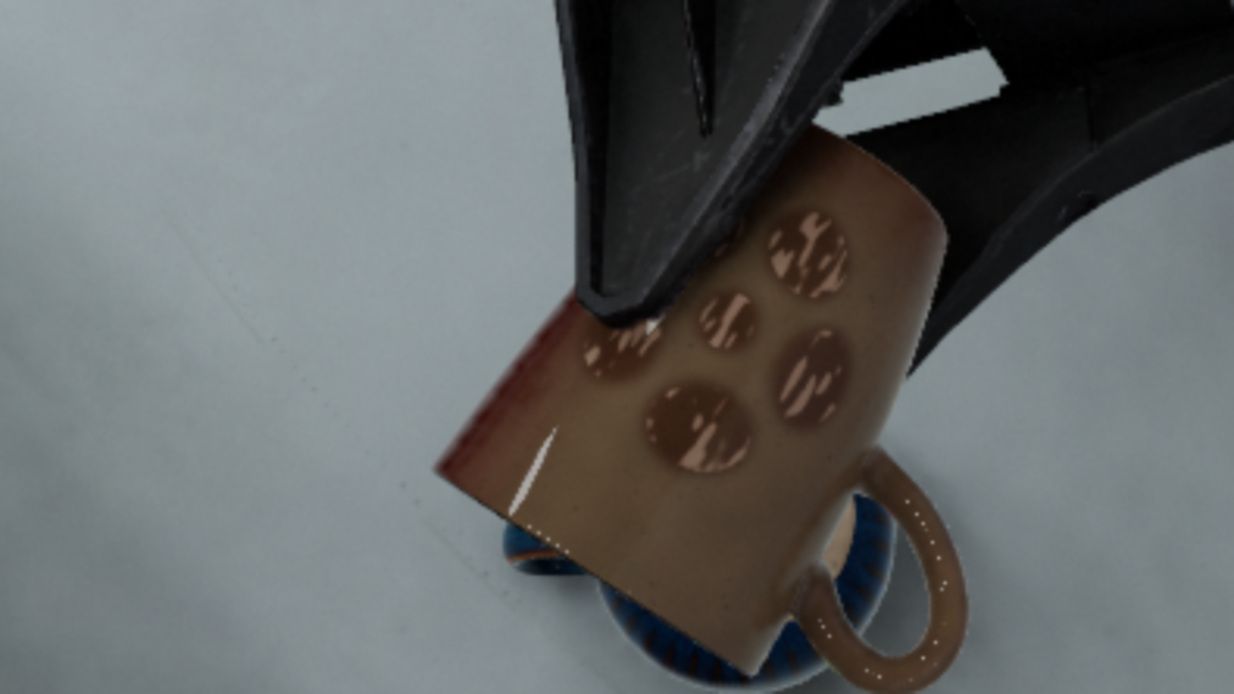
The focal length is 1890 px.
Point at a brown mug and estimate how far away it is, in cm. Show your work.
Location: (648, 442)
Edges: (657, 618), (927, 200)
Apparent size = sqrt((927 - 657)^2 + (618 - 200)^2) = 498 px
Physical size: about 8.7 cm
Distance = focal length * physical size / apparent size = 1890 * 8.7 / 498 = 33.0 cm
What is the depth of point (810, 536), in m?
0.32
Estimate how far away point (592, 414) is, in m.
0.31
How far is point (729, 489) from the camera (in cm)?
30.8
